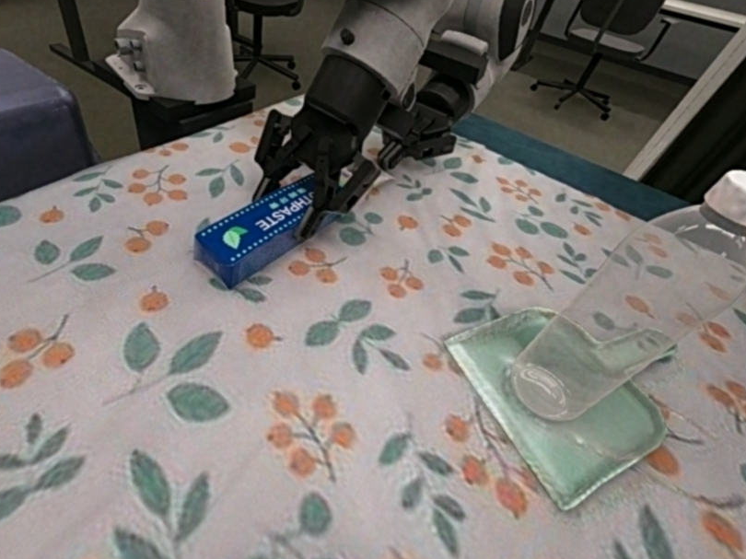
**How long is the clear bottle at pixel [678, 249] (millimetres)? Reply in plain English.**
Lengthwise, the clear bottle at pixel [678, 249] comes in at around 181 mm.

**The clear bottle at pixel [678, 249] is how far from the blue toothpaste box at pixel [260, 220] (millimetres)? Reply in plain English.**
Between the blue toothpaste box at pixel [260, 220] and the clear bottle at pixel [678, 249], the distance is 303 mm.

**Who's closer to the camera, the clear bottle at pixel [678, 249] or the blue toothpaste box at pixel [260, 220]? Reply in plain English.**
Between the blue toothpaste box at pixel [260, 220] and the clear bottle at pixel [678, 249], the nearer to the camera turns out to be the clear bottle.

